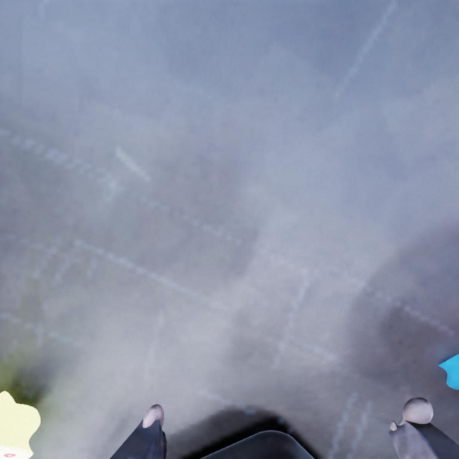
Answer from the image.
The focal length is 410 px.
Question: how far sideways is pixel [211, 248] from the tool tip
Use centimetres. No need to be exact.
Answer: About 2 centimetres left.

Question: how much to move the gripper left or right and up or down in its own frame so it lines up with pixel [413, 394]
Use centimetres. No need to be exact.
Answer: Move 9 centimetres right and 8 centimetres down.

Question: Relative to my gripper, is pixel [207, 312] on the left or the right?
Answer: I'd say left.

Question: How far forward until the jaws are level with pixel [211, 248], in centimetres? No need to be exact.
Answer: 8 centimetres.

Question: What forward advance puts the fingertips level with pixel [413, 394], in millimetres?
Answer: It's 80 millimetres.

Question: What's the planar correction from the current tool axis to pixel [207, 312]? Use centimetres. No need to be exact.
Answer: Move 2 centimetres left and 3 centimetres down.

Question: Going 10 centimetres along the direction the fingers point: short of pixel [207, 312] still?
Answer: No.

